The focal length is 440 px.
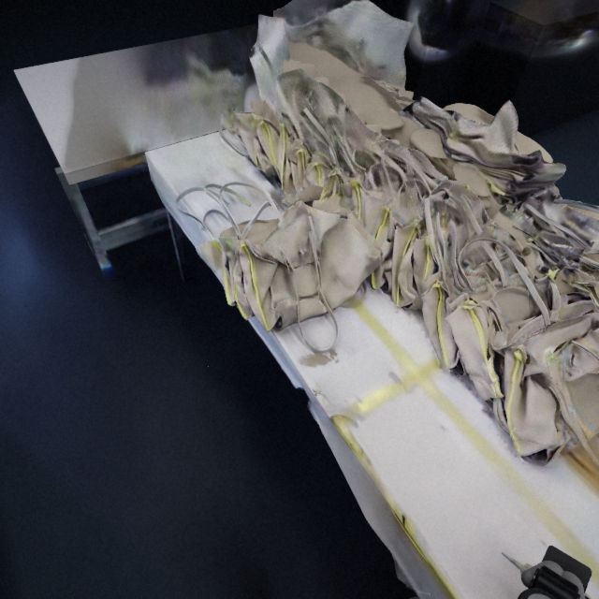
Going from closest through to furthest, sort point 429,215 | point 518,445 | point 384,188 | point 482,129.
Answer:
point 518,445, point 429,215, point 384,188, point 482,129

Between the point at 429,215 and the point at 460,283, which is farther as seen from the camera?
the point at 429,215

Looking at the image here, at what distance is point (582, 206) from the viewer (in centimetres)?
132.8

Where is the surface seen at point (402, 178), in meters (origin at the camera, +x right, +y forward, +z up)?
(0.327, 1.385, 0.383)

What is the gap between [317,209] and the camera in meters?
1.31

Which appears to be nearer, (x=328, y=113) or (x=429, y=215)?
(x=429, y=215)

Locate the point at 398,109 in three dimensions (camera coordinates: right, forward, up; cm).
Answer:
(38.9, 172.7, 74.6)

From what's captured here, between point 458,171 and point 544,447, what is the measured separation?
90.7 centimetres

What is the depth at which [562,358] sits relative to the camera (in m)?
1.05

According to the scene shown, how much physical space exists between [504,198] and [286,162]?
720mm

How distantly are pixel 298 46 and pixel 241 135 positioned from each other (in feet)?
1.85

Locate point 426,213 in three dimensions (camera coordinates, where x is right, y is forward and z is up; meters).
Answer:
(0.364, 1.259, 0.246)

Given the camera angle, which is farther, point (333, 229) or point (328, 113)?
point (328, 113)

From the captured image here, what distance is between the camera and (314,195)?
1484mm

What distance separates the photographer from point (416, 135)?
157.4 cm

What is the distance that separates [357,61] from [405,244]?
110.7cm

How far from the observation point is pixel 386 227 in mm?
1305

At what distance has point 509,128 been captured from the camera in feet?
4.76

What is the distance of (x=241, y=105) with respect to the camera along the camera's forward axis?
1.92 meters

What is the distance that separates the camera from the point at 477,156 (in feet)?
4.66

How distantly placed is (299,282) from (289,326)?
0.406ft

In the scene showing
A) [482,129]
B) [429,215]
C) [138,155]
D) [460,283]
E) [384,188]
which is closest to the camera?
[460,283]

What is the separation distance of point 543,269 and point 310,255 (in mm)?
634
